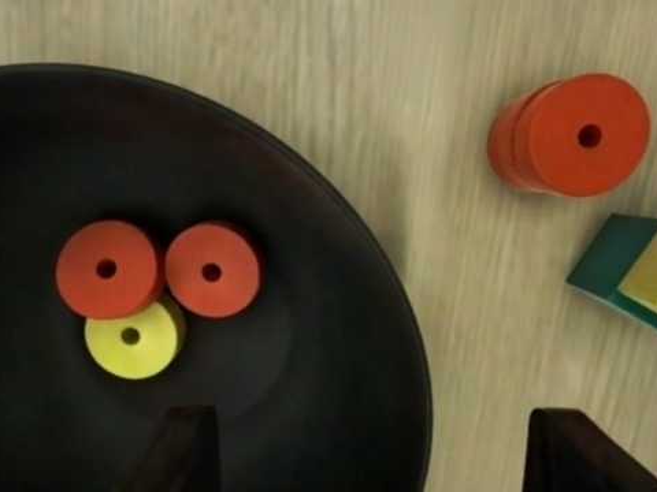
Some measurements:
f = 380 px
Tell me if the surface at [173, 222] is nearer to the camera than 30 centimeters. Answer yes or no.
yes
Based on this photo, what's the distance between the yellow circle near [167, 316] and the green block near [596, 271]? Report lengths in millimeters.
161 millimeters
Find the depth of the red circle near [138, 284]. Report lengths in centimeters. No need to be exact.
13 centimeters
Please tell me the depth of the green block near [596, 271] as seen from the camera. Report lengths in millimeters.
142 millimeters
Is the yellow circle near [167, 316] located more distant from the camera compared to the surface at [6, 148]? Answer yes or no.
yes
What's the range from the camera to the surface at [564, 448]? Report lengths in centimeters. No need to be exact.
5 centimeters
